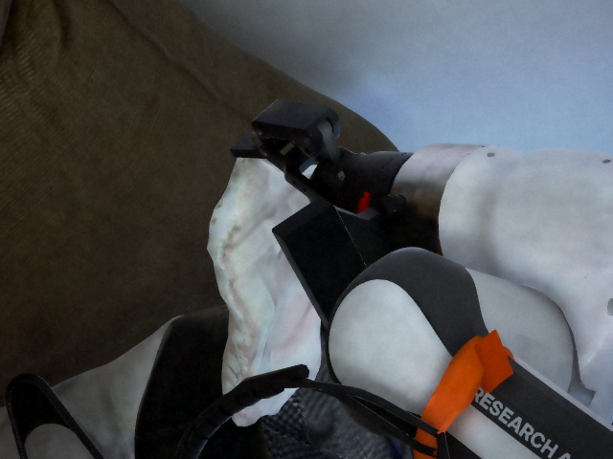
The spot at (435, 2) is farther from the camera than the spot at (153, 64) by 1.4 feet.
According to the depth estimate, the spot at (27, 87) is 4.0 feet from the camera.
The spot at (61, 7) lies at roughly 4.0 feet from the camera.
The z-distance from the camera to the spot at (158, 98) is 4.3 feet.
